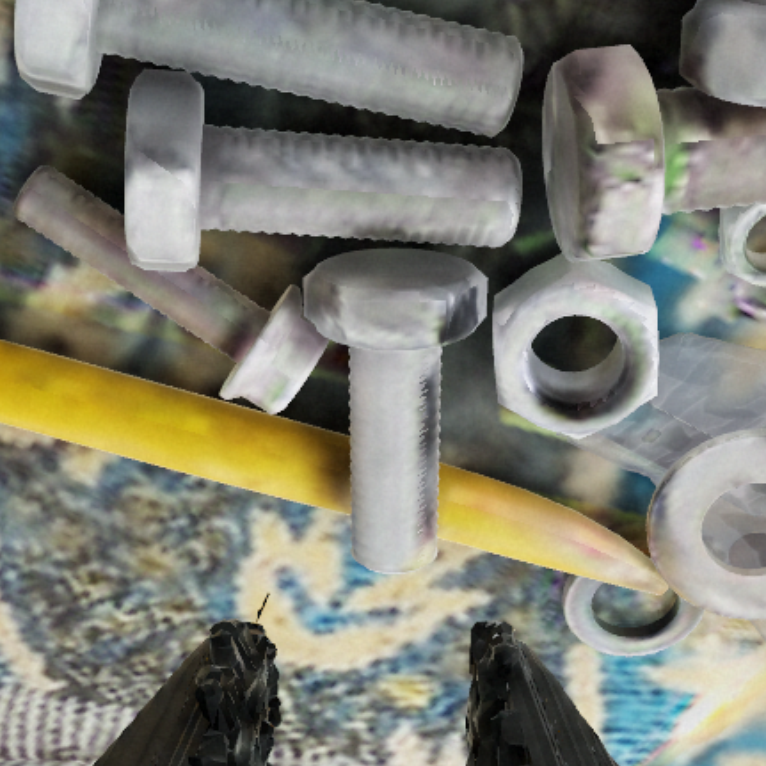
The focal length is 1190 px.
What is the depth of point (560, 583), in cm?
15.4
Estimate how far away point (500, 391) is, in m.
0.127
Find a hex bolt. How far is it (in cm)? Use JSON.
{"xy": [436, 295], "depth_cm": 11.4}
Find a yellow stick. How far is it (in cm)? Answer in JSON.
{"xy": [278, 445], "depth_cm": 13.4}
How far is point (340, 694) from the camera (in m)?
0.167
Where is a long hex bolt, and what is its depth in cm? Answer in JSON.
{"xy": [54, 25], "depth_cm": 9.9}
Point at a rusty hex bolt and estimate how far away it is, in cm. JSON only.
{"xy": [706, 141], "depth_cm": 10.7}
